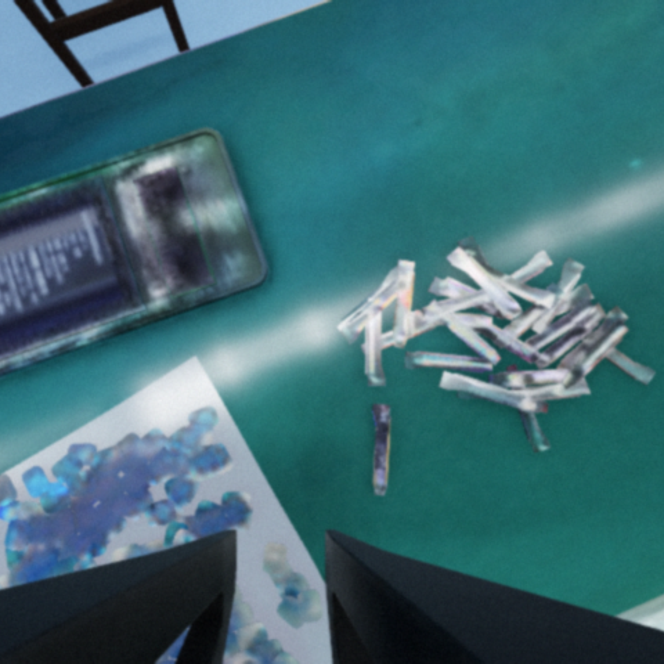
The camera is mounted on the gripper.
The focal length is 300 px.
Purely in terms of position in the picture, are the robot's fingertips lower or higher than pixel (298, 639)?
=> higher
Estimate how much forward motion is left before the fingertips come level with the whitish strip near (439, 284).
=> around 1.7in
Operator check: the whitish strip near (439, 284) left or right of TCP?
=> right
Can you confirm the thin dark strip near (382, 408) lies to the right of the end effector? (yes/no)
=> yes
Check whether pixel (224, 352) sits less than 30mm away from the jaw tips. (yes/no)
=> no
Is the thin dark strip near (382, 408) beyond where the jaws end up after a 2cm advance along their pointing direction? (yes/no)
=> yes
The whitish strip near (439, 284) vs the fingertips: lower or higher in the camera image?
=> higher
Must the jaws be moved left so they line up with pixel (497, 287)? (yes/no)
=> no
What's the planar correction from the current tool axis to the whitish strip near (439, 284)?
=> right: 2.6in, up: 3.4in
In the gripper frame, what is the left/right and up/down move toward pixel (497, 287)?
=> right: 3.5in, up: 3.3in
